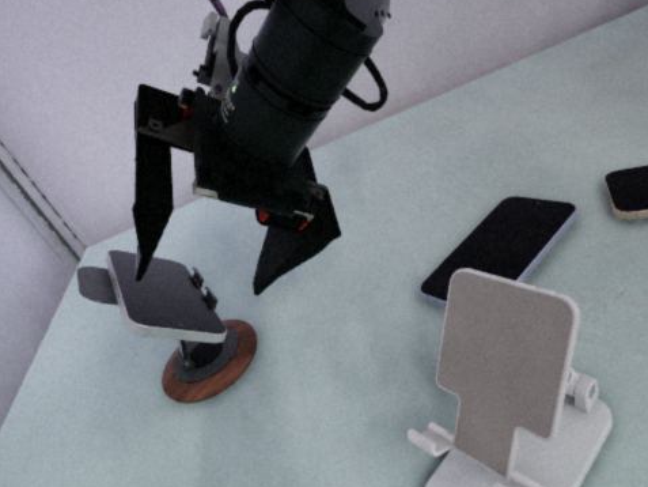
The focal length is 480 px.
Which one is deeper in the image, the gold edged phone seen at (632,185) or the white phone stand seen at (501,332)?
gold edged phone
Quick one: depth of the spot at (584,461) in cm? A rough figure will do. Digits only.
25
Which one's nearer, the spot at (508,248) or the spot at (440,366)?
spot at (440,366)
